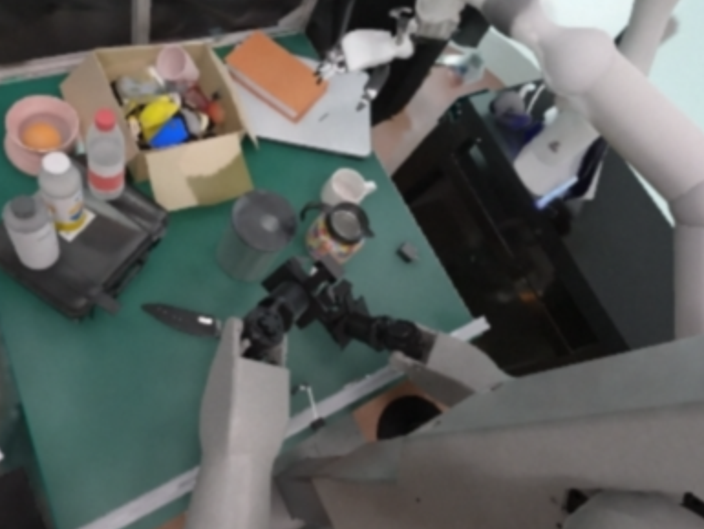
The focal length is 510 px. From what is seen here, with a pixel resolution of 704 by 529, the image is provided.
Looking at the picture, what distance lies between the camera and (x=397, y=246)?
127.9cm

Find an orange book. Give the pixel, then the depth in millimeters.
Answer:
[255,59], 1257 millimeters

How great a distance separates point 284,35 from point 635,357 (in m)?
1.195

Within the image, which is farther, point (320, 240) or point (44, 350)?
point (320, 240)

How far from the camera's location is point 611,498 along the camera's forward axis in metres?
0.452

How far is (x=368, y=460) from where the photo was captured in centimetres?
98.9

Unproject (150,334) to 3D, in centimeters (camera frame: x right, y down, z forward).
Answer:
(-39.9, 13.7, 95.0)

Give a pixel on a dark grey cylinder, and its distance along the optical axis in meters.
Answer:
[236,262], 0.990 meters

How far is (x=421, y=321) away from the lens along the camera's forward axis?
122.7 cm

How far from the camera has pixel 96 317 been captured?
0.915 m

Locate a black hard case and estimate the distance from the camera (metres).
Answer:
(88, 286), 0.814 metres

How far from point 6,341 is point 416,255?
0.898 metres

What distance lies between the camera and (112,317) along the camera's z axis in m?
0.928

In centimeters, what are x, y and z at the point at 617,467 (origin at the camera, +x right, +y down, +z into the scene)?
(20.5, 16.1, 45.3)

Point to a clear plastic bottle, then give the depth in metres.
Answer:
(108, 132), 0.725 metres

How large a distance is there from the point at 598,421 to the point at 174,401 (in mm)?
725

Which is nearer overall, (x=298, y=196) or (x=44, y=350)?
(x=44, y=350)

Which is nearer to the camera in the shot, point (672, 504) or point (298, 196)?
point (672, 504)

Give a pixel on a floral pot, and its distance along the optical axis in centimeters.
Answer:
(339,238), 107.7 centimeters

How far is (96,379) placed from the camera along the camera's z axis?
87.8 cm

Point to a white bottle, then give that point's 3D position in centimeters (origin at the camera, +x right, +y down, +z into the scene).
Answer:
(32, 222), at (-46.4, -6.1, 66.3)

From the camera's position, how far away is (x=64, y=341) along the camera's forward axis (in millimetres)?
876

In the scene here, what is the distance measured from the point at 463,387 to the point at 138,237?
0.637 metres
